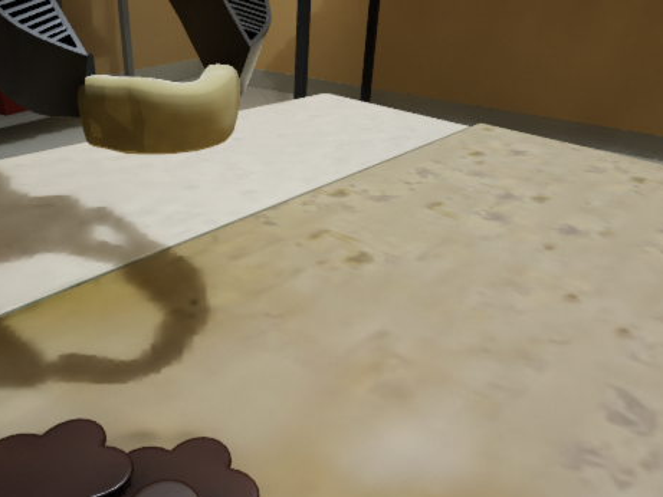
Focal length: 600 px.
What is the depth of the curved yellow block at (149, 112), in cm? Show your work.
Real span ≈ 4.7 cm
Opposite edges: (80, 119), (238, 105)
Span in pixels = √((238 − 80)² + (119 − 105)²) = 159 px
Depth = focal length × real span ÷ span in pixels = 600 × 4.7 ÷ 159 = 17.7 cm
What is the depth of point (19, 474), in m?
0.156
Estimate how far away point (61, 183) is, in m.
0.347
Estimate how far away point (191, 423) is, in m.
0.185
